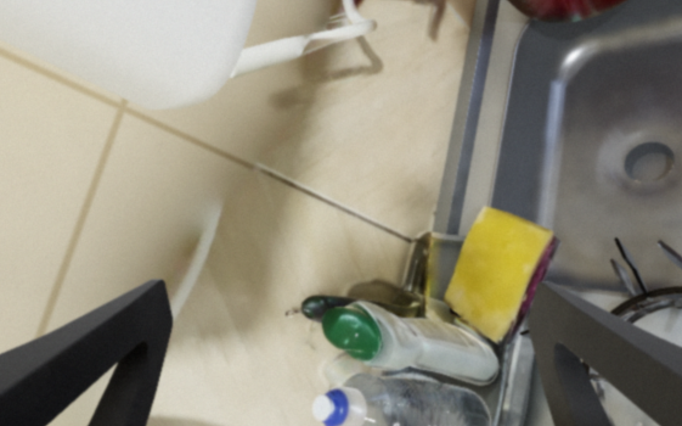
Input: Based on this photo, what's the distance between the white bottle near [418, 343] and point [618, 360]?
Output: 31.5 cm.
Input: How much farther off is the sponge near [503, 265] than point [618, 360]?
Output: 39.2 cm.
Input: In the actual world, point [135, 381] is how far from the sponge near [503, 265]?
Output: 42.6 cm.
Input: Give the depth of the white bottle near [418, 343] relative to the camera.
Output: 38.7 cm.
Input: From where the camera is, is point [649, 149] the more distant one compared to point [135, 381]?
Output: Yes.
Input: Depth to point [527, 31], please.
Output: 65.2 cm.
